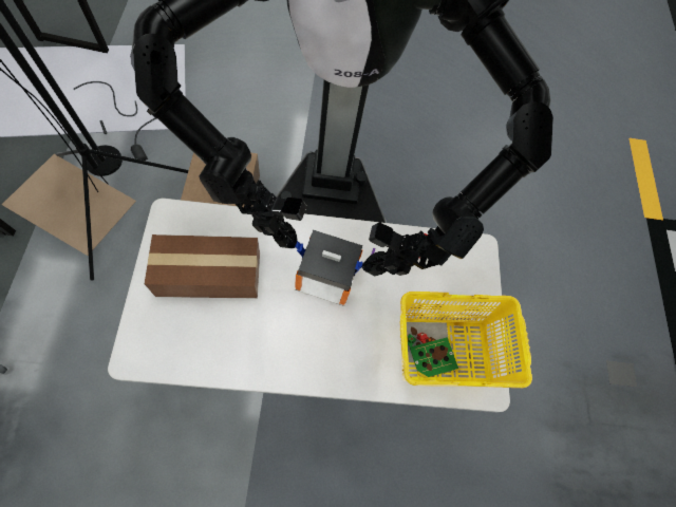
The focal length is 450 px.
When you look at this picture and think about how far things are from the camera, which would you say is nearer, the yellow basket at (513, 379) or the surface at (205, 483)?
The yellow basket at (513, 379)
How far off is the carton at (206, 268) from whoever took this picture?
Approx. 1.30 meters
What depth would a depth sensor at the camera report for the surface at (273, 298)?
Approx. 1.41 meters
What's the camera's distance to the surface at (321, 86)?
Approx. 2.63 meters
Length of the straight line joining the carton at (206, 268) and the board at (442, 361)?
Approx. 0.76 meters
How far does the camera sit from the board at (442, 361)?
Approx. 1.38 meters
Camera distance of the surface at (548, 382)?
Approx. 2.08 meters
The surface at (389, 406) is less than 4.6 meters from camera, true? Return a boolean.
True
